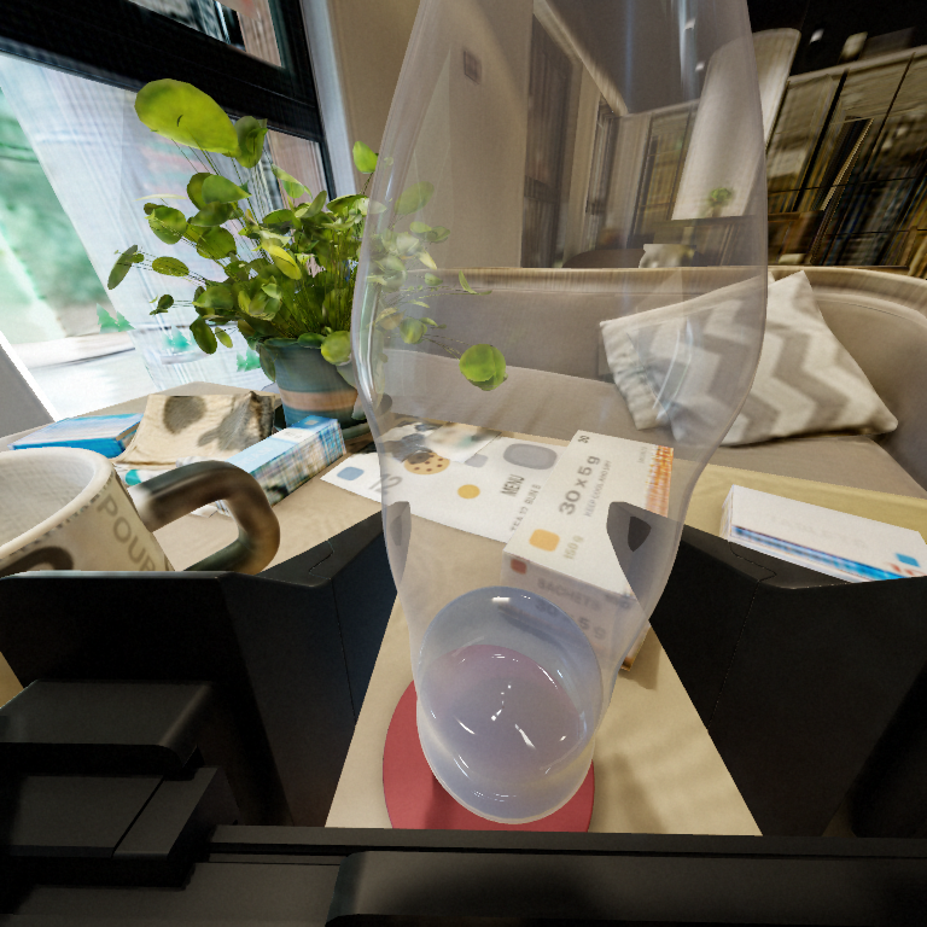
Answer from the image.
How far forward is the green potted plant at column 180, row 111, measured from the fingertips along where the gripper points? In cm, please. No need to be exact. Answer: 22 cm
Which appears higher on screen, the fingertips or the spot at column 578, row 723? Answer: the fingertips
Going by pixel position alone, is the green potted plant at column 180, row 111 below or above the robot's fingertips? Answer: above
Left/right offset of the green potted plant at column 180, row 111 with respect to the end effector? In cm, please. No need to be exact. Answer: 22 cm left
